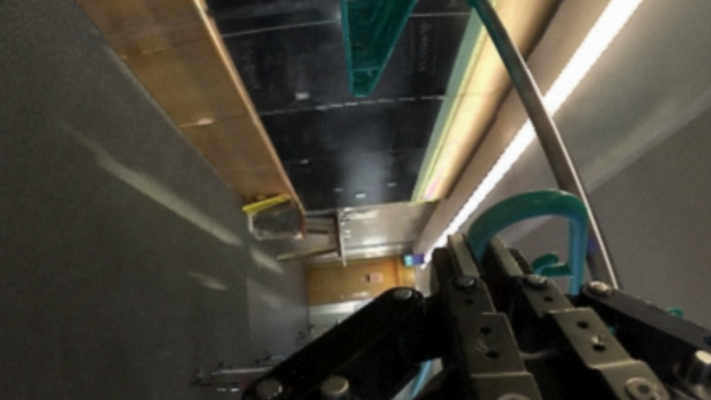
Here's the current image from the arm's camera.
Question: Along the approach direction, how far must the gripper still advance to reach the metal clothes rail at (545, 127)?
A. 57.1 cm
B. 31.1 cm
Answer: B.

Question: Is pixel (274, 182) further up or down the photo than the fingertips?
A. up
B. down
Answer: A.

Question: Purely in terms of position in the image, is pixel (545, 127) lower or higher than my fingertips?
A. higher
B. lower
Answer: A.

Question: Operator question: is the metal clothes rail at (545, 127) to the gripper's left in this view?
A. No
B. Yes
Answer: A.

